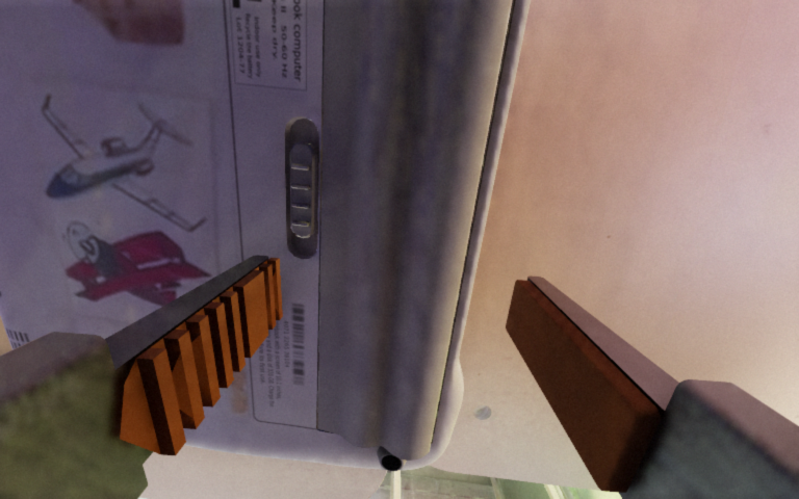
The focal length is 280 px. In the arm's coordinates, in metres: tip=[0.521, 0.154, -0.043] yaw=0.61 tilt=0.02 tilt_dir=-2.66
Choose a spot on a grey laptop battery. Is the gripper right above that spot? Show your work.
Grey laptop battery: at (382, 231)
Where the gripper would land: (399, 263)
Offset right in the image ≈ -0.006 m
Offset up in the image ≈ 0.010 m
Image right, in the arm's axes = (cos(yaw), sin(yaw)) = (cos(0.61), sin(0.61)) = (0.820, 0.573)
Image up, in the arm's axes = (-sin(yaw), cos(yaw)) = (-0.573, 0.820)
Move = offset right × image right + offset up × image up = -0.006 × (0.820, 0.573) + 0.010 × (-0.573, 0.820) = (-0.011, 0.005) m
Target = tip + move = (0.521, 0.154) + (-0.011, 0.005) = (0.510, 0.159) m
Distance to move = √((-0.011)² + 0.005²) = 0.012 m
Lined up (within 0.02 m)? 0.012 < 0.02, so yes
